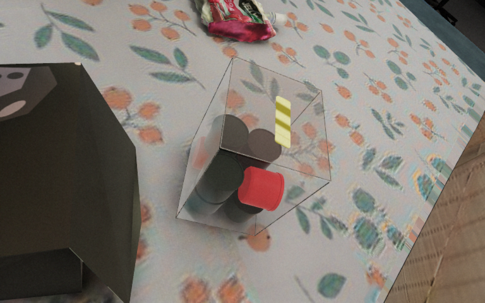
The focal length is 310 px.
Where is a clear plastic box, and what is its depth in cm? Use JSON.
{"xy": [292, 117], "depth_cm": 20.3}
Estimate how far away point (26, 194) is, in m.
0.13
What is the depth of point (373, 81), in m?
0.50
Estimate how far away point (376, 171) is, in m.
0.39
